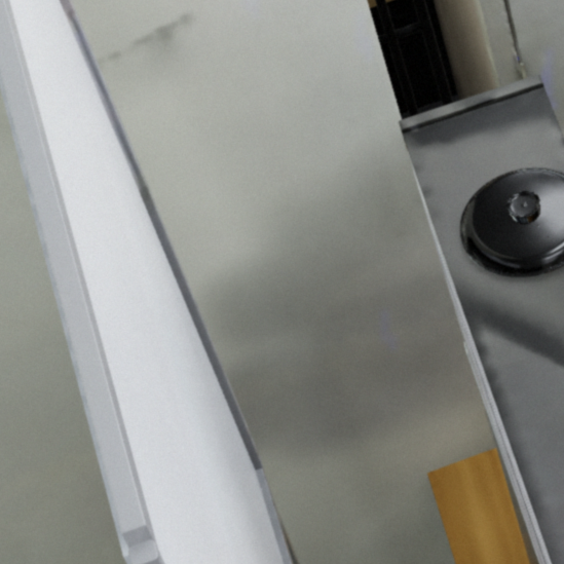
Of the surface at (152, 388) and the surface at (182, 226), the shallower in depth is the surface at (152, 388).
The camera sees the surface at (421, 70) at a depth of 445 cm.
A straight line from the surface at (152, 388) to the surface at (421, 70) would be 233 cm long.
The straight-line distance between the surface at (245, 472) and the surface at (182, 226) is 32 cm.
